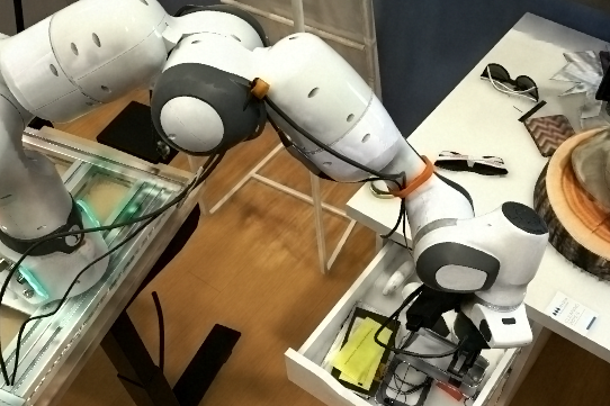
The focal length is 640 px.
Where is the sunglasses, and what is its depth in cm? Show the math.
Position in the image: (527, 84)
Opposite edges: (482, 71), (537, 94)
Size in the image = sqrt((537 - 482)^2 + (94 - 71)^2) = 60 px
Physical size: about 13.2 cm
Depth = focal length * physical size / size in the image = 640 * 13.2 / 60 = 140.8 cm
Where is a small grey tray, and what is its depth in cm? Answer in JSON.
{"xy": [411, 360], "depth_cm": 113.0}
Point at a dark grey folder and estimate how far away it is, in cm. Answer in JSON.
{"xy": [333, 372], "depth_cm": 118.4}
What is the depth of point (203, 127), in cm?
67.4
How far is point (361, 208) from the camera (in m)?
1.23
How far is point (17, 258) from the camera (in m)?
1.00
